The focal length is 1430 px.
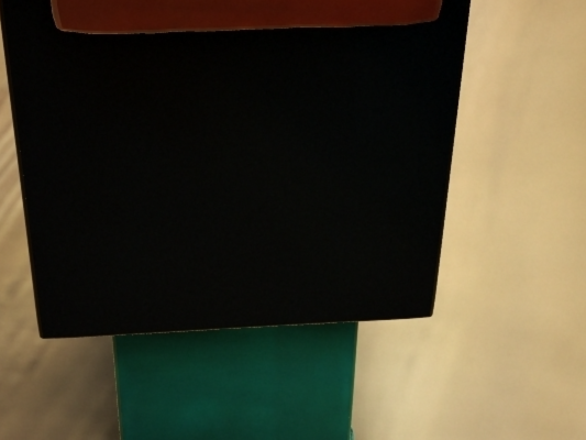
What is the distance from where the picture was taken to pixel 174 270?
0.749 ft

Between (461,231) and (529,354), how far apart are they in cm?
4.2

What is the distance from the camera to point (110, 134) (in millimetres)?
211

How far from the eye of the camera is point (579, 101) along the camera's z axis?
0.38m

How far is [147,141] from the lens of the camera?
212 millimetres

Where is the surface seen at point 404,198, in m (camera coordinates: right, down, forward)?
(0.017, -0.003, 0.224)

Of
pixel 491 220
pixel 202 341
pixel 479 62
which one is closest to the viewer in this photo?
pixel 202 341

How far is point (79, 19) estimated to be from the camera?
0.585ft

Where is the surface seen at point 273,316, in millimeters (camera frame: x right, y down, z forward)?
(-3, 16, 237)

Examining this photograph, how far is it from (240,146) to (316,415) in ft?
0.24

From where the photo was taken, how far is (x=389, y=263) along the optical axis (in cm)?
23.2

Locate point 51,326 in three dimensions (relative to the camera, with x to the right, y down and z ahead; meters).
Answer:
(-0.039, 0.017, 0.233)

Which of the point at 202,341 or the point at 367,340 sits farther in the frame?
the point at 367,340

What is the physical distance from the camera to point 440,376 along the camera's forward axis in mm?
295

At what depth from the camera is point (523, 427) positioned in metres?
0.28

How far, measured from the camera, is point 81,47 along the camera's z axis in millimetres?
201

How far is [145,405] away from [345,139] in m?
0.07

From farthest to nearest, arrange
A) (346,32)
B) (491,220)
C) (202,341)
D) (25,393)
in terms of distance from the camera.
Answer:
(491,220) > (25,393) > (202,341) > (346,32)

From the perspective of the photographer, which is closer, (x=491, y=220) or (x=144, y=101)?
(x=144, y=101)

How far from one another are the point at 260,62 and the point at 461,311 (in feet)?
0.40

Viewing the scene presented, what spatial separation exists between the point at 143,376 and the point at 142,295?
3.3 cm

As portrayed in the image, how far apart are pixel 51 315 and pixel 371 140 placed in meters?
0.06

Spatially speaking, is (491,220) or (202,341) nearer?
(202,341)
